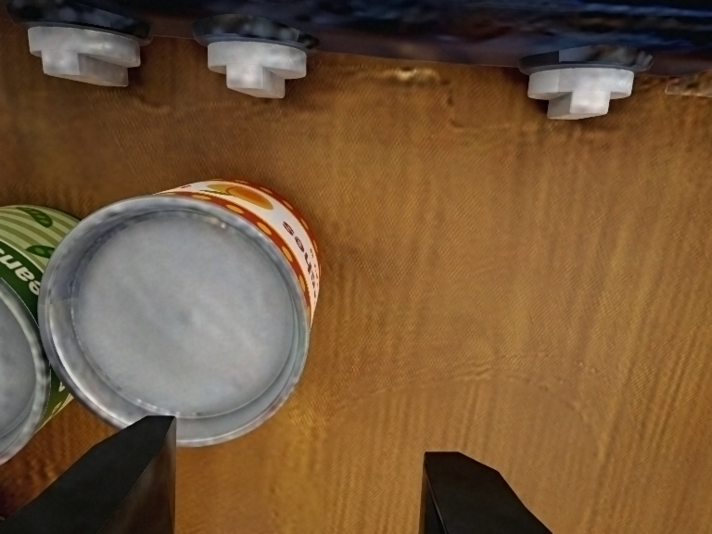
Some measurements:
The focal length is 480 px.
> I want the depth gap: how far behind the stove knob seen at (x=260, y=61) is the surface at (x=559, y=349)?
5.5 centimetres.
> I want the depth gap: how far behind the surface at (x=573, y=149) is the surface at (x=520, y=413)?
2.6 centimetres.
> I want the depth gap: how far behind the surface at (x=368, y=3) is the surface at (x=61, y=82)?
4.3 centimetres.
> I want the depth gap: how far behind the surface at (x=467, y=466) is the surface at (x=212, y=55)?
5.0 centimetres.
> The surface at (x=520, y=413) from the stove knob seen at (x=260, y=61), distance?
15.6 centimetres.
